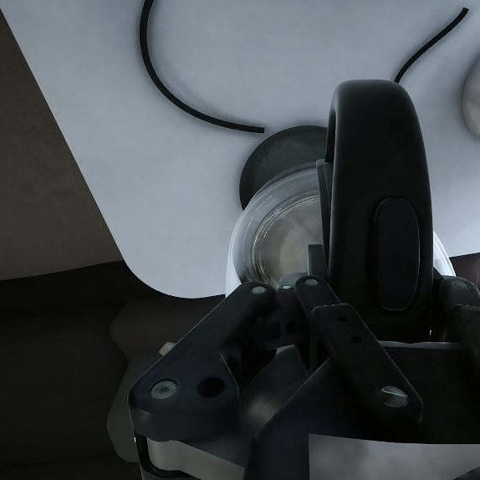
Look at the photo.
1. Tell me the gap between the fingertips and the black power cord near (150,72). Report lengths in millimetres.
about 265 mm
